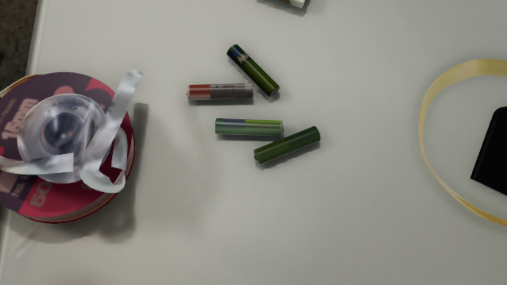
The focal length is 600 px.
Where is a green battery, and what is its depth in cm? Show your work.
Position in the image: (241, 56)
Endpoints: (230, 47), (275, 92)
Size in the image = sqrt((275 - 230)^2 + (92 - 47)^2) = 64 px
Real size: about 4.4 cm
Depth = focal length * real size / size in the image = 600 * 4.4 / 64 = 41.2 cm
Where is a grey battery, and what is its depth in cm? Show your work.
Position in the image: (232, 91)
Endpoints: (186, 92), (252, 90)
Size in the image = sqrt((252 - 186)^2 + (92 - 90)^2) = 66 px
Real size: about 4.4 cm
Depth = focal length * real size / size in the image = 600 * 4.4 / 66 = 40.0 cm
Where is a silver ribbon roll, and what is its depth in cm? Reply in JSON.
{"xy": [69, 150], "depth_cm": 33.4}
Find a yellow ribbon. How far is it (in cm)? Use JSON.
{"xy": [488, 64], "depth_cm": 41.5}
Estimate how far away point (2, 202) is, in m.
0.343
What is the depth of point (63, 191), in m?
0.347
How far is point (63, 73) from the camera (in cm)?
38.0
